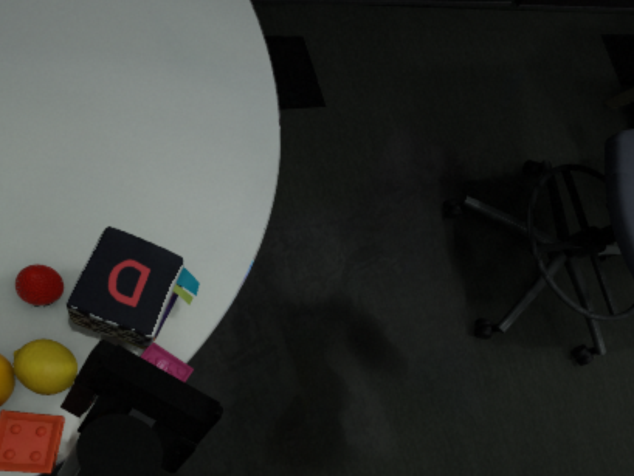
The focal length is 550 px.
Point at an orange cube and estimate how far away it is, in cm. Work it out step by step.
Pixel: (25, 431)
Endpoints: (22, 472), (28, 412)
Size in pixels = √((28 - 22)² + (472 - 412)²) = 60 px
Physical size ≈ 5.5 cm
Depth = focal length × physical size / size in pixels = 550 × 5.5 / 60 = 50.4 cm
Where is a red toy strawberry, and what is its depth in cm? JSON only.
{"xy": [44, 287], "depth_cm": 56.2}
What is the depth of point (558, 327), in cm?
188.2
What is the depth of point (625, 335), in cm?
200.3
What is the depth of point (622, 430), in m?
1.89
